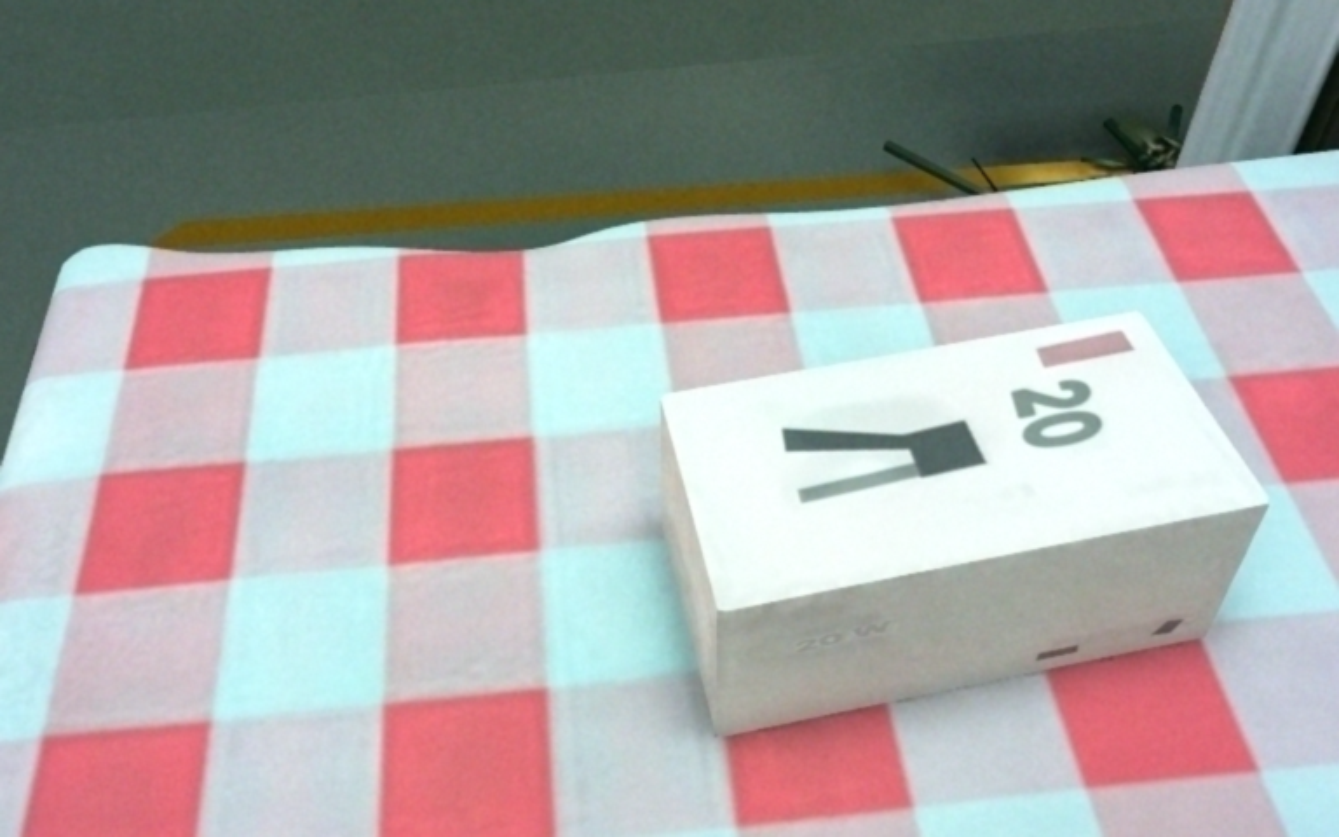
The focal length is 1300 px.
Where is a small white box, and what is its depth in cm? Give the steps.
Position in the image: (1041, 555)
Endpoints: (673, 569), (1237, 452)
Apparent size = √((1237 - 673)² + (569 - 452)²) = 576 px
True size ≈ 12.8 cm
Depth = focal length × true size / apparent size = 1300 × 12.8 / 576 = 28.9 cm
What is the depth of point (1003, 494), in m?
0.284
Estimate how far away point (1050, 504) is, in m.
0.281
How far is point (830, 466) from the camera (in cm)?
29.0
